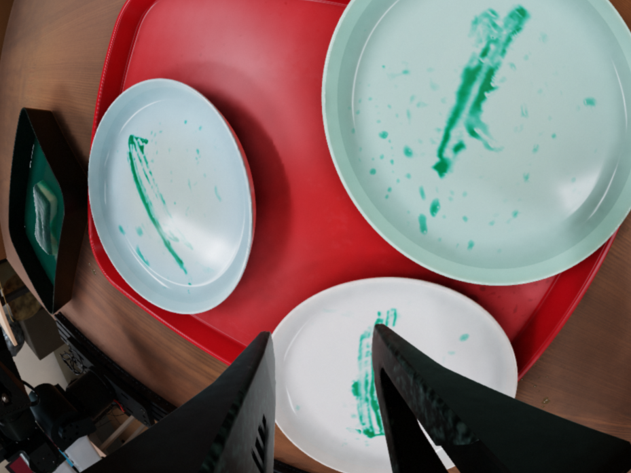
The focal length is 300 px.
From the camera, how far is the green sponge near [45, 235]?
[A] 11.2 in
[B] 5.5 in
A
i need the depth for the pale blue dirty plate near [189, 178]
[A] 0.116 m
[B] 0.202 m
B
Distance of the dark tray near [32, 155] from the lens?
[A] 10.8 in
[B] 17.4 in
A
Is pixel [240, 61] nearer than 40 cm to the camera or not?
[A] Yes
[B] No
A
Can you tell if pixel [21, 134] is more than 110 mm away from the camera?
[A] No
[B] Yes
B
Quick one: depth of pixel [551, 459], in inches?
0.9 in
